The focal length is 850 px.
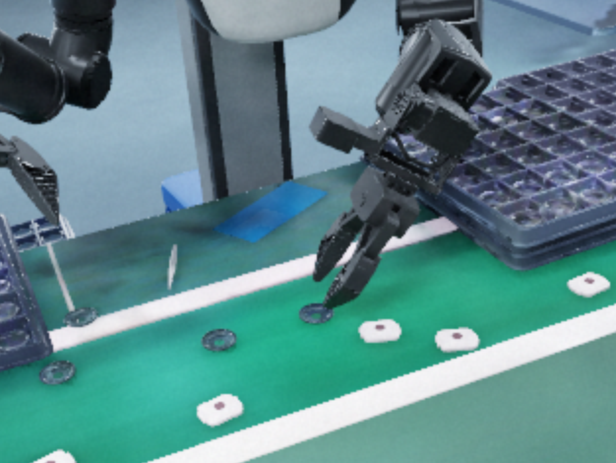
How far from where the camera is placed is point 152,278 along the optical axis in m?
1.197

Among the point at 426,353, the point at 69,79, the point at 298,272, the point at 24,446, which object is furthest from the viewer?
the point at 298,272

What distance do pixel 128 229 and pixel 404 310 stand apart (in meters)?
0.478

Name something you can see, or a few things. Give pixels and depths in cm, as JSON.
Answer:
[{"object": "blue rectangular sheet", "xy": [270, 209], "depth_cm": 135.1}, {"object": "white conveyor rail", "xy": [126, 316], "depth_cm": 111.5}]

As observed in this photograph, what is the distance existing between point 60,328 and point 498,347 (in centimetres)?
56.4

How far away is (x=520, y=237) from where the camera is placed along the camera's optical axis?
114.3 cm

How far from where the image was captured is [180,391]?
98.2cm

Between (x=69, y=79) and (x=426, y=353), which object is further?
(x=69, y=79)

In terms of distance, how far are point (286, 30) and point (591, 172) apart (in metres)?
0.511

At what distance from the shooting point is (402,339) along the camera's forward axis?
1.046 m

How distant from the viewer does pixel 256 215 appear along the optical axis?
1.336 metres

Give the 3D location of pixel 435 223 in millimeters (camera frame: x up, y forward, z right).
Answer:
(10, 1283, 190)

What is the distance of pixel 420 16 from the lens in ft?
4.101

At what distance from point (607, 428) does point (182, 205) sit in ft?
4.313

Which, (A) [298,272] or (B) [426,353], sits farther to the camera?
(A) [298,272]

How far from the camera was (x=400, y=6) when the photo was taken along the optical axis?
125.9 centimetres

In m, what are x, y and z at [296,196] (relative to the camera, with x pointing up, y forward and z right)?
(0.056, 1.387, -0.020)

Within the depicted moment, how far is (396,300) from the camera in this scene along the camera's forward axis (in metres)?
1.122
